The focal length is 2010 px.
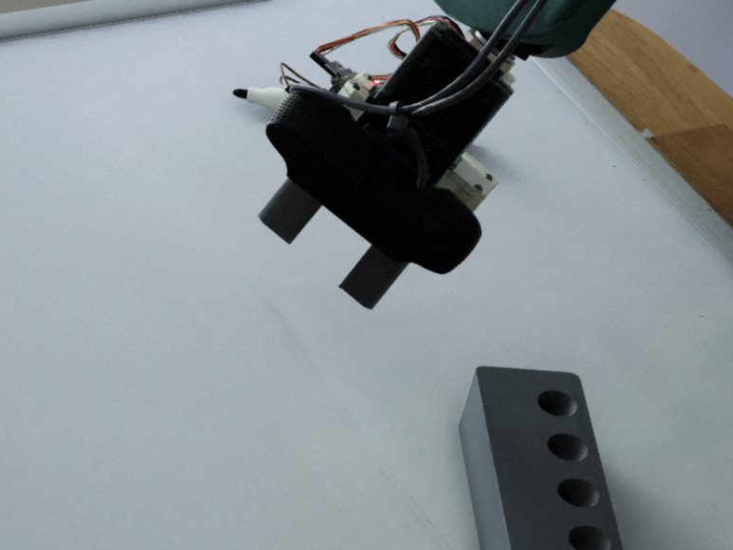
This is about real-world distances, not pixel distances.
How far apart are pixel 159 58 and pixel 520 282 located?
23.7cm

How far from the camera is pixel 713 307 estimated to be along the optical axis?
0.992 m

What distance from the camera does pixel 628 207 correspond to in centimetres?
104.3

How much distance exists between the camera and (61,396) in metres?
0.860

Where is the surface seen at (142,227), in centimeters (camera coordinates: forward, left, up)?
(95.7, 10.7, 2.3)

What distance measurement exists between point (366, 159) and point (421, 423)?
0.534 ft

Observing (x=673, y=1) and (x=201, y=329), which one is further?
(x=673, y=1)

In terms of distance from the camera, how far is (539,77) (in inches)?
44.13

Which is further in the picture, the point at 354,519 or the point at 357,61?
the point at 357,61

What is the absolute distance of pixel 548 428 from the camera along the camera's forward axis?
0.852 meters

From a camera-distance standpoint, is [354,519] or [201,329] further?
[201,329]

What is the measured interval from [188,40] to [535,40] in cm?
32.9

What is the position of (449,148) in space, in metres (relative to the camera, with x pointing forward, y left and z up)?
(0.782, -0.032, 0.049)

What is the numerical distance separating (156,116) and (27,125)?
67 mm

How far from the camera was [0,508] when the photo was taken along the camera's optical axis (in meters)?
0.806

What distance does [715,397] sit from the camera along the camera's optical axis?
94.0 cm

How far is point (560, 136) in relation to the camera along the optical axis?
108.1 cm
